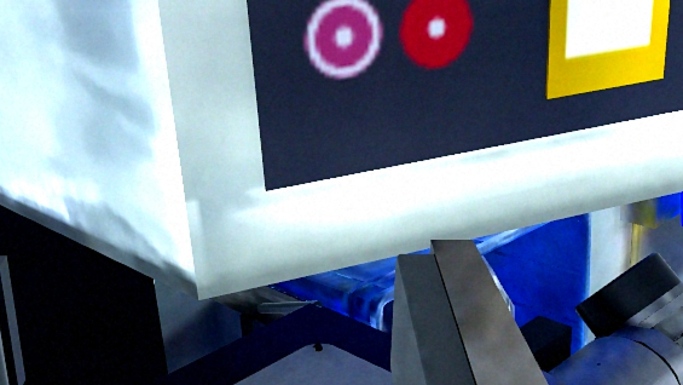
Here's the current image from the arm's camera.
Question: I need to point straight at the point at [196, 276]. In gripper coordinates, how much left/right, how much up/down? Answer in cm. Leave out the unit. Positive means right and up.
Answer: [-1.0, -3.6]

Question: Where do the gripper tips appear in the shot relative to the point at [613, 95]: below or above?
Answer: below

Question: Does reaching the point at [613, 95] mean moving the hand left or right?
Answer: right

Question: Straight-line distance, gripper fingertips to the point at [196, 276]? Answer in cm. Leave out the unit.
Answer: 8.4

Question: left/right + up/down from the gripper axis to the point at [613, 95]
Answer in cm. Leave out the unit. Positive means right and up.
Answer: [7.1, -1.1]

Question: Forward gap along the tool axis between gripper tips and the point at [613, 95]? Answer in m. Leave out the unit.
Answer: 0.105

